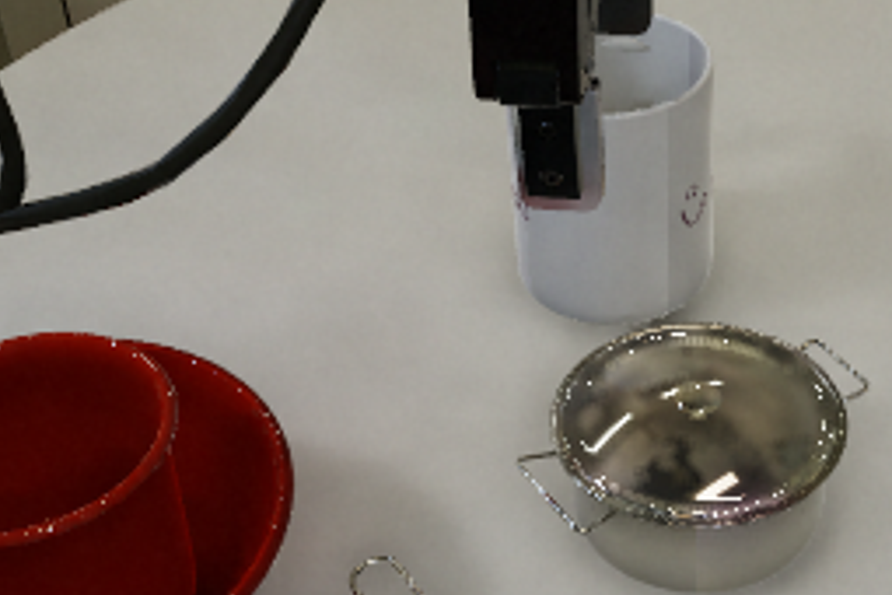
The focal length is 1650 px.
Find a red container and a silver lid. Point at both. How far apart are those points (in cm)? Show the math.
Red container: at (15, 491), depth: about 55.3 cm
Silver lid: at (739, 400), depth: about 54.0 cm
Difference across the image: about 24.4 cm
Depth difference = 55.3 - 54.0 = 1.3 cm
Distance = sqrt(difference across the image^2 + depth difference^2) = sqrt(24.4^2 + 1.3^2) = 24.4 cm
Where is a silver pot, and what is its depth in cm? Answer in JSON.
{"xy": [669, 565], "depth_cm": 53.0}
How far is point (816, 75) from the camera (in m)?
0.788
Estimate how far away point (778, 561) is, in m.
0.537
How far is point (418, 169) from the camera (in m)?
0.743
